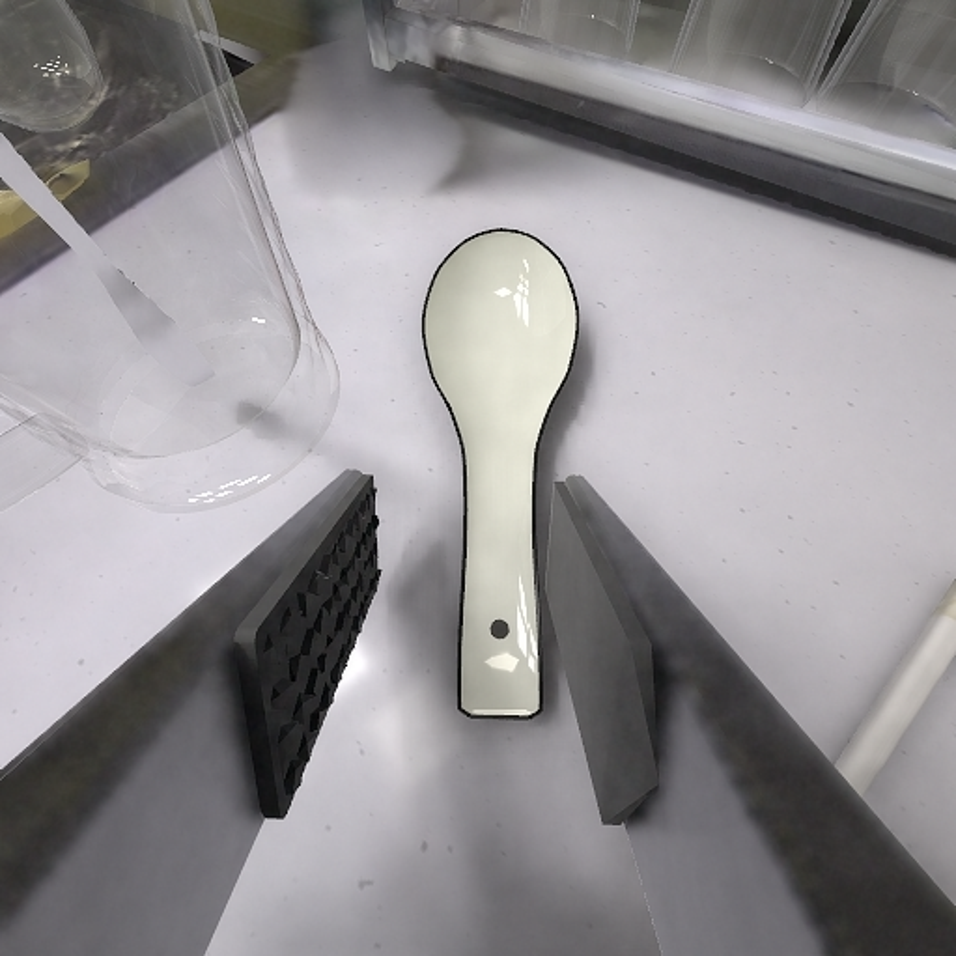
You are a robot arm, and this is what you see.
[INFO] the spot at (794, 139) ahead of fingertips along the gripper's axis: 4 inches.
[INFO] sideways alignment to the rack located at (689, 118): 3 inches to the right.
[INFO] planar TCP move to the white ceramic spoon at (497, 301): 0 inches to the right / 2 inches up.
